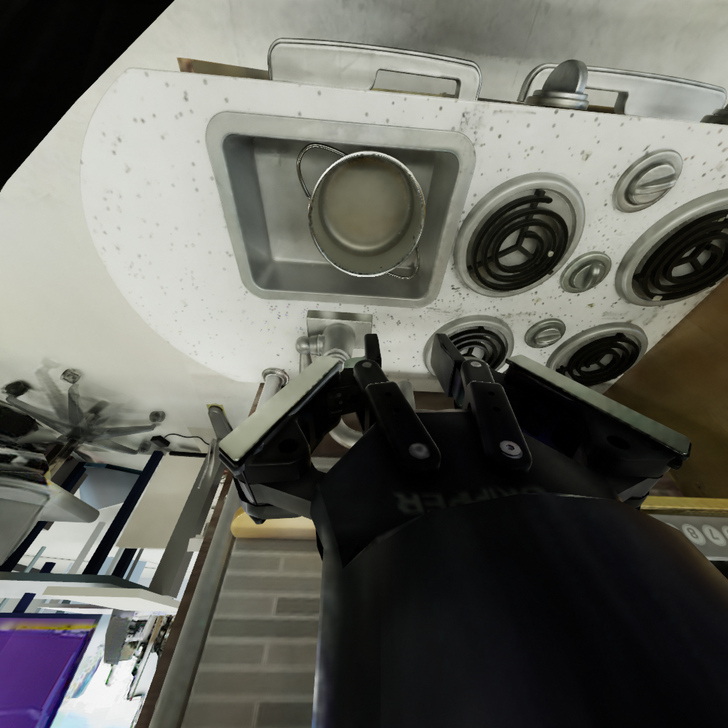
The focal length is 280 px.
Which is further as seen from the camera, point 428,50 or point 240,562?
point 428,50

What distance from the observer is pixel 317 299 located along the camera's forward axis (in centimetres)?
37.4

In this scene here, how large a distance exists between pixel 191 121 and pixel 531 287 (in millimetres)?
393

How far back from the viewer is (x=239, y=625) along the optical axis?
0.850ft

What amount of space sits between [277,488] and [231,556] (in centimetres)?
29.7

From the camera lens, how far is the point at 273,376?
0.468m

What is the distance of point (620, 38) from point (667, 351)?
686 mm

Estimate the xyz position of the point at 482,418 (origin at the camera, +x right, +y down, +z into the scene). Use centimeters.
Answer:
(3.8, 1.7, 9.0)

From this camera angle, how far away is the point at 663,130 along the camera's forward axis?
25.2 cm

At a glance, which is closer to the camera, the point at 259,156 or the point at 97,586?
the point at 259,156

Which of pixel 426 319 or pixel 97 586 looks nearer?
pixel 426 319

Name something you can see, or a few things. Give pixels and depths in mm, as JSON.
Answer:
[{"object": "tap lever", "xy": [301, 345], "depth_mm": 368}, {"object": "oven knob", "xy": [575, 73], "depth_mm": 255}, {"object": "silver pot", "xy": [372, 214], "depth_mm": 361}, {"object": "hob knob", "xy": [663, 172], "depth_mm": 263}]

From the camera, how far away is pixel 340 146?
1.029ft

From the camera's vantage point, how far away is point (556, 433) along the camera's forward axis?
0.369 feet

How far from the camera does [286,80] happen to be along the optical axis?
323 millimetres

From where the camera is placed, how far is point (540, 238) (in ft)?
0.986

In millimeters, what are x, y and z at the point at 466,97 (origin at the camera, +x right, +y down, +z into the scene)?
(120, -314, 332)

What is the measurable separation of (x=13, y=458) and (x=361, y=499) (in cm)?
187.6
